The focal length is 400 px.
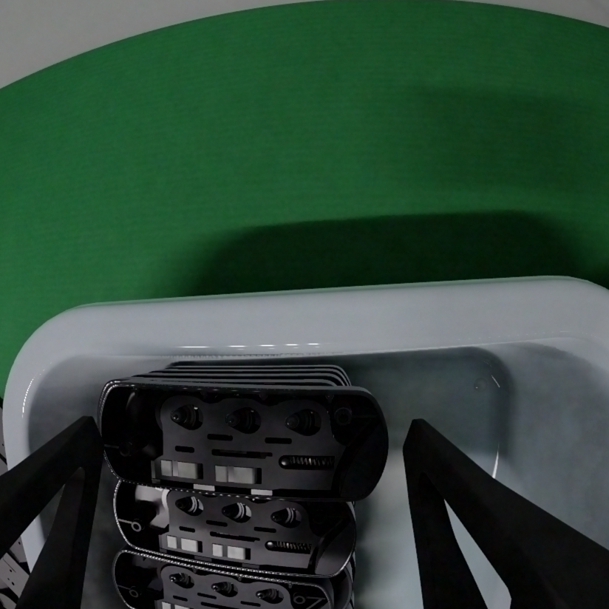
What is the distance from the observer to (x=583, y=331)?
0.263 ft

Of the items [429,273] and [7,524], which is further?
[429,273]

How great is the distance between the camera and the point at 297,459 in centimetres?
10.4

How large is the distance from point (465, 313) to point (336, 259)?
0.092 metres

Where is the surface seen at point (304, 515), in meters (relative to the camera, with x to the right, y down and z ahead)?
(0.001, 0.067, 0.115)

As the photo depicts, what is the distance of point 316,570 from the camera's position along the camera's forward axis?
113mm

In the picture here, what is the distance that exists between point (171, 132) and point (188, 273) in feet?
0.251

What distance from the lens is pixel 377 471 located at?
0.332 ft

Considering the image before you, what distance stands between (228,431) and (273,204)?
0.108 meters

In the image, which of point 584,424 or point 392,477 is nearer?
point 584,424

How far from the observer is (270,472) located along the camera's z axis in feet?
0.340

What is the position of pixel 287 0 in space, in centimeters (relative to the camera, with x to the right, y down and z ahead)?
(-0.5, -17.1, 17.9)

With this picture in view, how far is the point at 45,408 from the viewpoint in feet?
0.361

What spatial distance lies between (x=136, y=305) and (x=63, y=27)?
0.209 metres

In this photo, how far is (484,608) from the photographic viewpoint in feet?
0.245

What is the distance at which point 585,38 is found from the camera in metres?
0.159

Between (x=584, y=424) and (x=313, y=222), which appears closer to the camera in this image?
(x=584, y=424)
